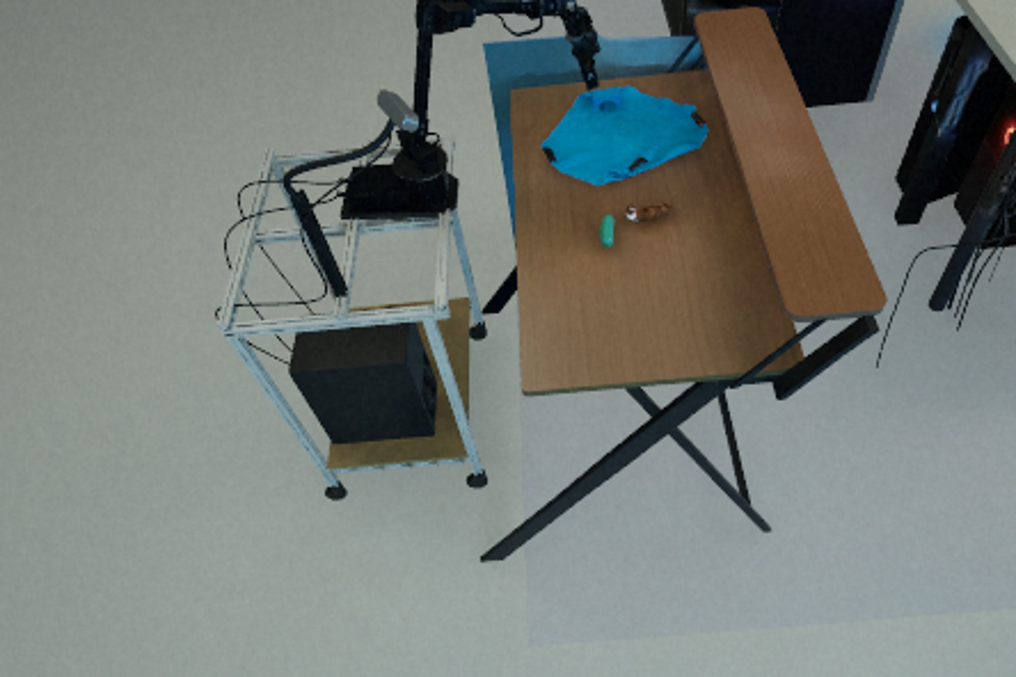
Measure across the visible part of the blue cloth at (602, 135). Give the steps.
True size ~ 34.3 cm
Edge pixels: (545, 155), (695, 105)
Apparent size = sqrt((695 - 545)**2 + (155 - 105)**2) = 158 px
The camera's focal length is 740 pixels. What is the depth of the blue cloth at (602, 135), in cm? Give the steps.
Distance from the camera = focal length * true size / apparent size = 740 * 34.3 / 158 = 160.6 cm
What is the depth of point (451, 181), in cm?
148.9
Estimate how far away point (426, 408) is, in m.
1.698
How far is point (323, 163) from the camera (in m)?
1.094
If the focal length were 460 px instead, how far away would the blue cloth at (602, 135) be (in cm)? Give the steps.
Distance from the camera = focal length * true size / apparent size = 460 * 34.3 / 158 = 99.9 cm
